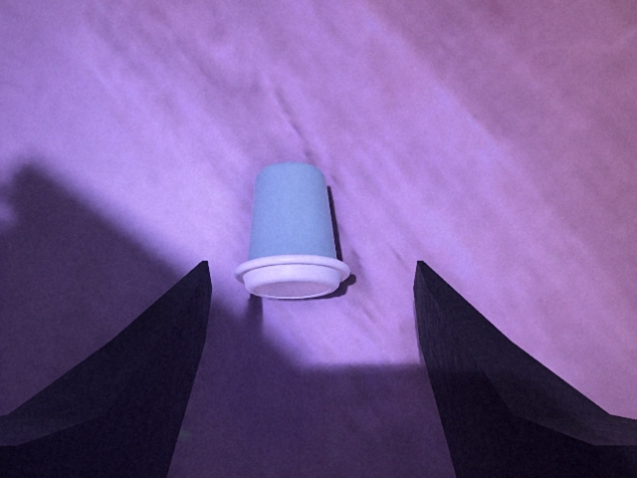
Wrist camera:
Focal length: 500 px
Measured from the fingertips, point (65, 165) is 0.108 m away.
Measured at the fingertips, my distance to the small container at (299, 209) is 0.030 m.
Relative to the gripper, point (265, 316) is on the left.
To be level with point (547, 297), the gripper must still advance 0.039 m.
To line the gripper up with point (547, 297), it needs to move 0.091 m right.
